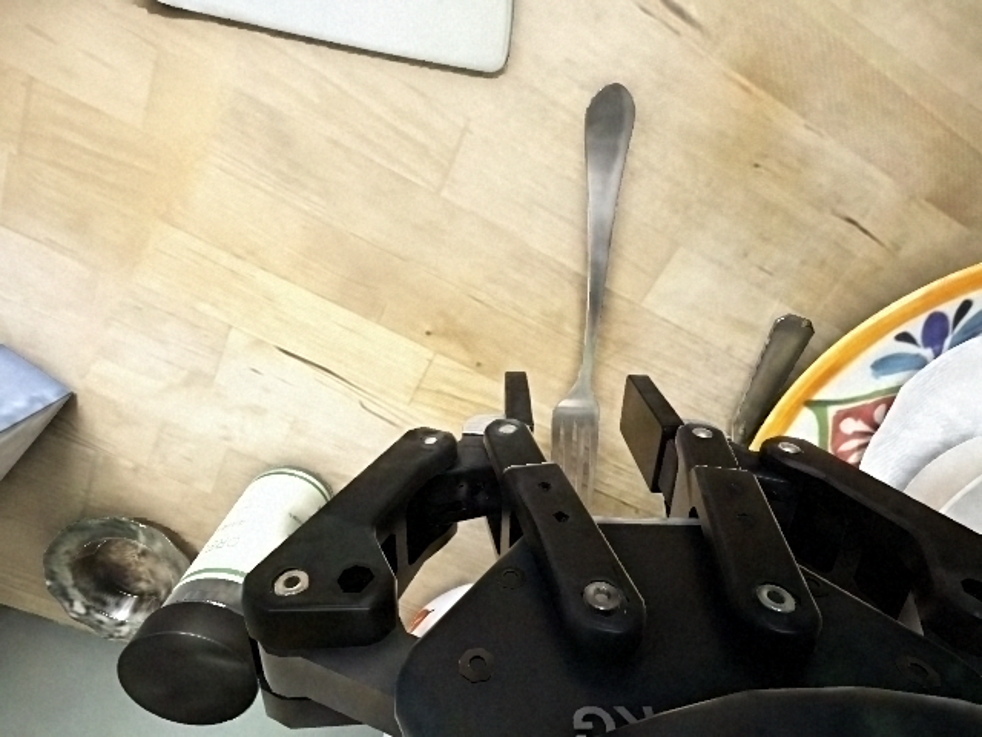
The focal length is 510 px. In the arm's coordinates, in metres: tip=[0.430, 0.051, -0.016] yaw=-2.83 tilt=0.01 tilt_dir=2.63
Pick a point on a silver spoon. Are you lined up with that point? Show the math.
Silver spoon: at (771, 383)
Where the gripper would land: (545, 324)
Gap right in the image ≈ 0.116 m
Gap up in the image ≈ -0.027 m
Image right, in the arm's axes = (cos(yaw), sin(yaw)) = (cos(-2.83), sin(-2.83)) = (-0.952, -0.307)
Image up, in the arm's axes = (-sin(yaw), cos(yaw)) = (0.307, -0.952)
Move = gap right × image right + gap up × image up = 0.116 × (-0.952, -0.307) + (-0.027) × (0.307, -0.952) = (-0.119, -0.010) m
New position = tip + move = (0.430, 0.051) + (-0.119, -0.010) = (0.311, 0.041) m
Distance to move = √((-0.119)² + (-0.010)²) = 0.119 m
Lined up (within 0.02 m)? 0.119 ≥ 0.02, so no
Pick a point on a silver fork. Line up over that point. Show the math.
Silver fork: at (602, 115)
Where the gripper would land: (545, 324)
Gap right in the image ≈ 0.017 m
Gap up in the image ≈ 0.092 m
Image right, in the arm's axes = (cos(yaw), sin(yaw)) = (cos(-2.83), sin(-2.83)) = (-0.952, -0.307)
Image up, in the arm's axes = (-sin(yaw), cos(yaw)) = (0.307, -0.952)
Move = gap right × image right + gap up × image up = 0.017 × (-0.952, -0.307) + 0.092 × (0.307, -0.952) = (0.012, -0.093) m
New position = tip + move = (0.430, 0.051) + (0.012, -0.093) = (0.442, -0.042) m
Distance to move = √(0.012² + (-0.093)²) = 0.094 m
Lined up to begin with (within 0.02 m)? 0.094 ≥ 0.02, so no
